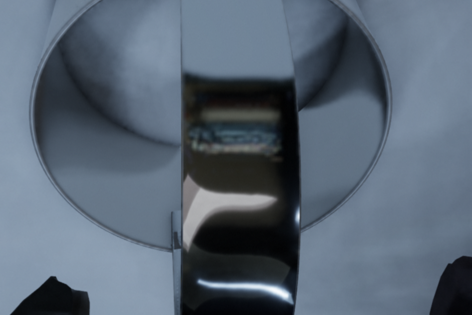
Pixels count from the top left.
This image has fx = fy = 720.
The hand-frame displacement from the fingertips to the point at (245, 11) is 0.1 centimeters left, 3.4 centimeters up and 1.9 centimeters forward.
